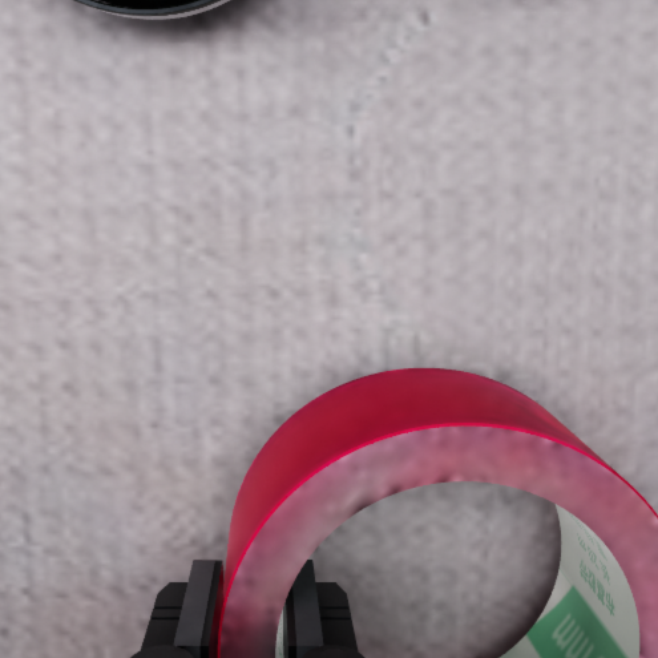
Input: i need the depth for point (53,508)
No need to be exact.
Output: 9 inches.
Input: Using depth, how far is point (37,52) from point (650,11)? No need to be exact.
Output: 6 inches.
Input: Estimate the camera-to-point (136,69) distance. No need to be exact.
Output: 8 inches.
